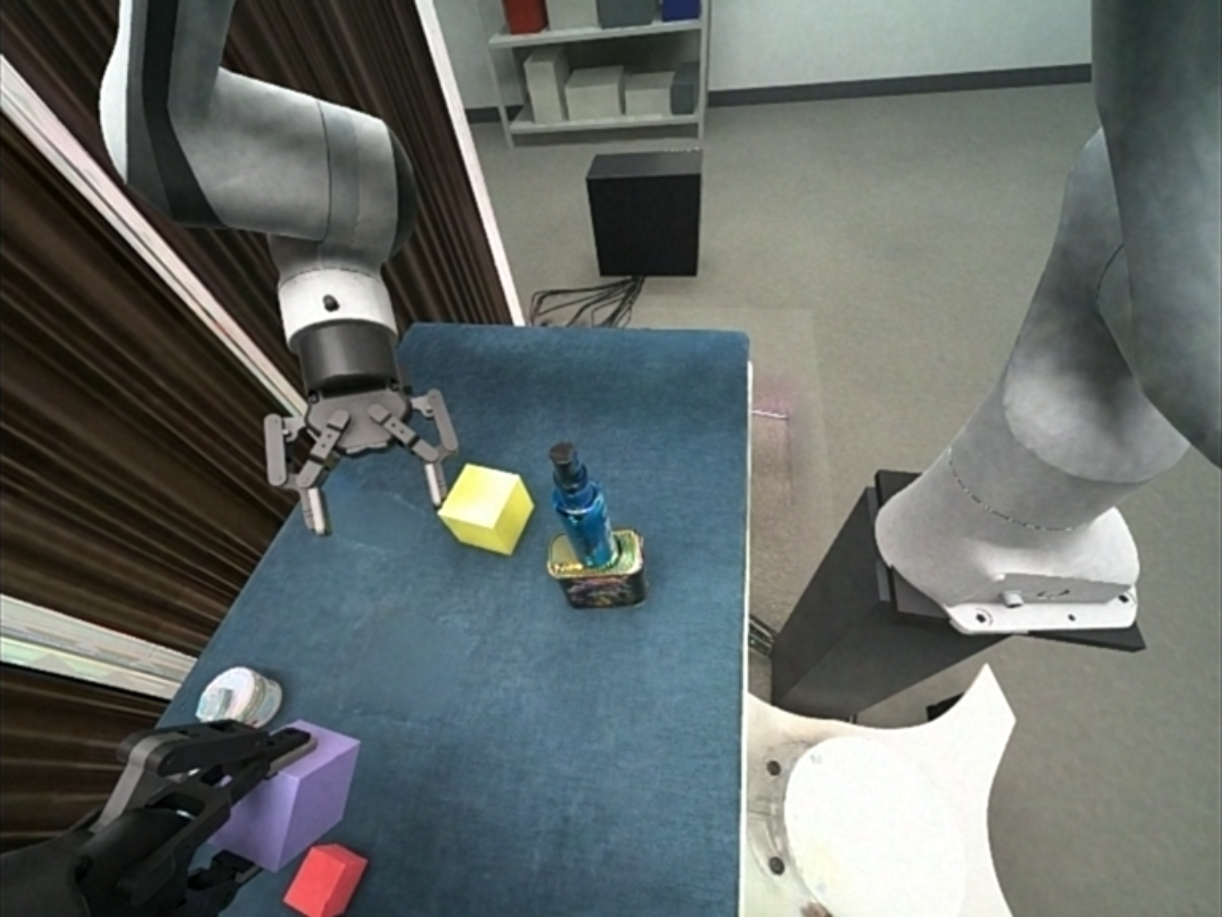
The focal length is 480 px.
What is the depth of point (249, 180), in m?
0.311
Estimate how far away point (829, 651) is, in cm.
65.7
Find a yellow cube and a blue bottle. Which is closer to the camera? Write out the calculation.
Yellow cube: pixel (500, 500), depth: about 52.9 cm
Blue bottle: pixel (595, 537), depth: about 40.0 cm
Comparison: 40.0 < 52.9
Closer: blue bottle
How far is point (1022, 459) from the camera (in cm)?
33.4
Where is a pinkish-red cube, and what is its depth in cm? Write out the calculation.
Position in the image: (314, 889)
Edges: (300, 869), (351, 894)
Apparent size = sqrt((351 - 300)^2 + (894 - 869)^2) = 57 px
True size: about 4.7 cm
Depth = focal length * true size / apparent size = 480 * 4.7 / 57 = 39.6 cm
